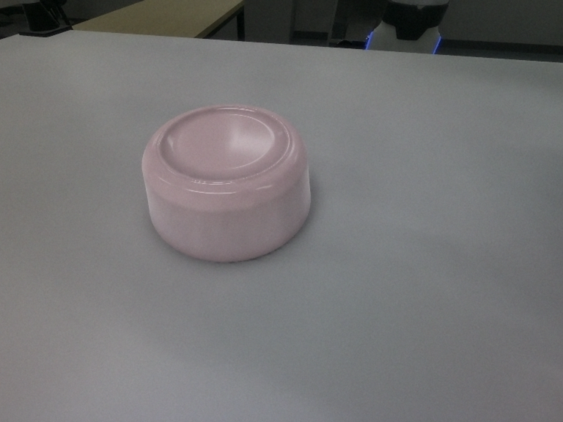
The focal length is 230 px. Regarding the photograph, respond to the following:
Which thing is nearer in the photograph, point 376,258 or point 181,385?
point 181,385

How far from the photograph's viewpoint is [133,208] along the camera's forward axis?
149mm

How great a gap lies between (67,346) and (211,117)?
14.9 centimetres

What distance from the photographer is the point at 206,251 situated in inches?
4.89

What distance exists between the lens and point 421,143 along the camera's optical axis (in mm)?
229

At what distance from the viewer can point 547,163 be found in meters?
0.22

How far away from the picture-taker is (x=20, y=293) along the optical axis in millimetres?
105

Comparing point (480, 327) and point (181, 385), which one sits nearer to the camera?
point (181, 385)

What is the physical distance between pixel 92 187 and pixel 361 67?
0.38 meters

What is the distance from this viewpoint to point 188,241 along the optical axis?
0.12 metres

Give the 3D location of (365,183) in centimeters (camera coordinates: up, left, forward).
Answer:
(2.2, -6.2, 18.7)

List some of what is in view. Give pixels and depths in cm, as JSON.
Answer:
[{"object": "pink bowl", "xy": [240, 195], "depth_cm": 10.7}]

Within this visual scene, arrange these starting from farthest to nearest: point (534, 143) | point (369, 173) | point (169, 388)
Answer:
point (534, 143) > point (369, 173) > point (169, 388)

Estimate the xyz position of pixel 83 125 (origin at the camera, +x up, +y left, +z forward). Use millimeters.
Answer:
(89, 209, 207)

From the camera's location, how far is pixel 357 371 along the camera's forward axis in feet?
0.35

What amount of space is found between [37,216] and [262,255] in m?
0.16

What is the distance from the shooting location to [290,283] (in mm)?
128

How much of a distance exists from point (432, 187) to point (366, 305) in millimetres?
116
